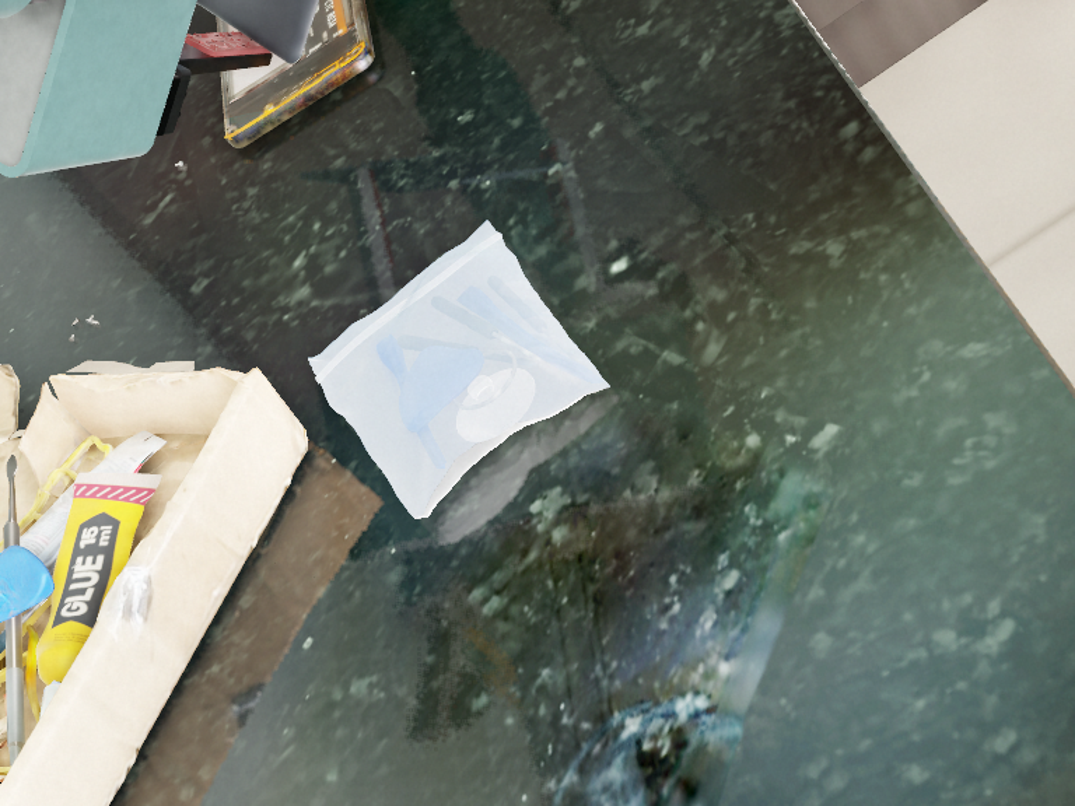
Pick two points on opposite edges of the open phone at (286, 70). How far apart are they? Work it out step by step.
Physical span ≈ 7.2 cm
Endpoints: (224, 111), (368, 18)
Span in pixels = sqrt((368 - 224)^2 + (111 - 18)^2) = 171 px
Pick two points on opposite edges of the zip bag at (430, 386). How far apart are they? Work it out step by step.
Physical span ≈ 7.5 cm
Endpoints: (361, 437), (545, 305)
Span in pixels = sqrt((545 - 361)^2 + (437 - 305)^2) = 226 px
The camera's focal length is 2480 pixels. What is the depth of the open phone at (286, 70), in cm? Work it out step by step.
Depth = focal length * physical span / span in pixels = 2480 * 7.2 / 171 = 104.4 cm
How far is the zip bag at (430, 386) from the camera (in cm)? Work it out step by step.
Depth = focal length * physical span / span in pixels = 2480 * 7.5 / 226 = 82.3 cm
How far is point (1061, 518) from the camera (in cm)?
63.8
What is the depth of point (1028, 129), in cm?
208.3
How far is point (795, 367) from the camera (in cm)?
73.4
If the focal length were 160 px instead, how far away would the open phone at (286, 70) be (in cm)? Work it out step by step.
Depth = focal length * physical span / span in pixels = 160 * 7.2 / 171 = 6.7 cm
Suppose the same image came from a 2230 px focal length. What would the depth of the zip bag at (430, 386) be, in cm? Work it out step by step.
Depth = focal length * physical span / span in pixels = 2230 * 7.5 / 226 = 74.0 cm
